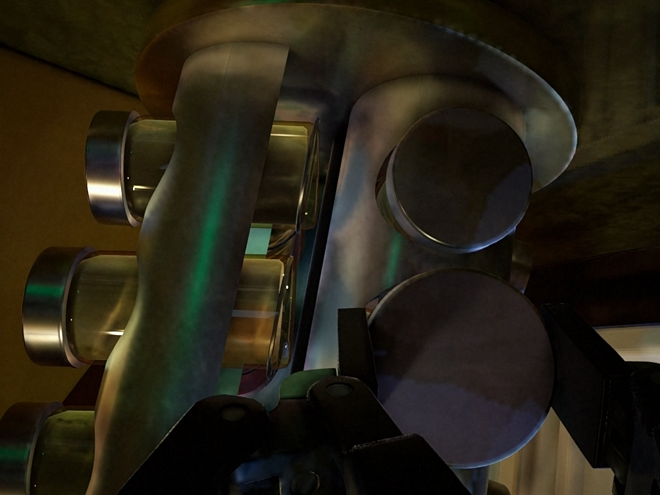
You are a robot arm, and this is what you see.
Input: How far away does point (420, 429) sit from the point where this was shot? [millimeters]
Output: roughly 150 mm
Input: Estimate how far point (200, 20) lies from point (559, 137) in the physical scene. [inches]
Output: roughly 5.7 in
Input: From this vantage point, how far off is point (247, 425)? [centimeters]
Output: roughly 10.9 cm
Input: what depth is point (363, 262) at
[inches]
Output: roughly 9.0 in
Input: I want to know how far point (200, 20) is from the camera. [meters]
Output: roughly 0.230 m
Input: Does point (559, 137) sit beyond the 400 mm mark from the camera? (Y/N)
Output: N
